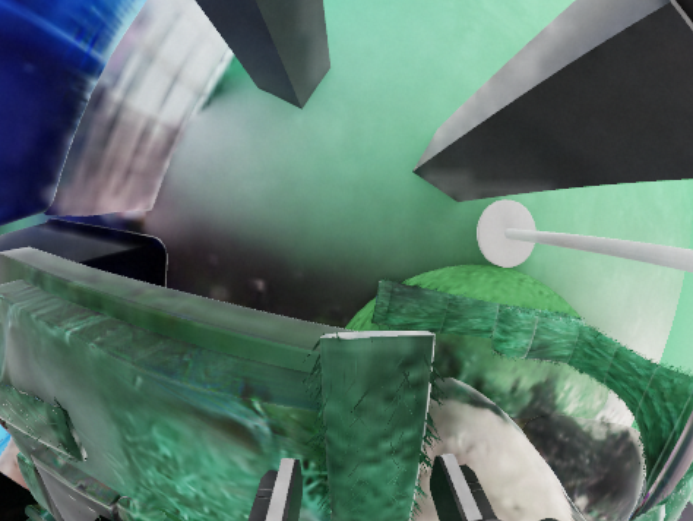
which is nearer, the point at column 75, row 81 or the curved green strip located at column 652, row 385 Answer: point at column 75, row 81
i need the depth for the point at column 139, row 111
Use millimeters. Leave out the unit. Answer: 527
The point at column 392, row 318 — depth, in millimeters? Leave out the unit. Answer: 763
Give me the depth of the point at column 559, row 176. Use millimeters. Leave out the unit. Answer: 312
Between the point at column 392, row 318 and the curved green strip located at column 652, row 385, what's the distance, in millimeters? Leave out the unit. Answer: 632
Tell which is farther away: the point at column 587, row 21 or the point at column 391, row 287. Answer: point at column 391, row 287
How much is the distance from the point at column 559, row 176 to the point at column 75, row 81, in millimeters? Leave out the unit. Answer: 721
how far away is the point at column 190, row 106 from the camera in this shot
Use millimeters. Leave out the unit. Answer: 696
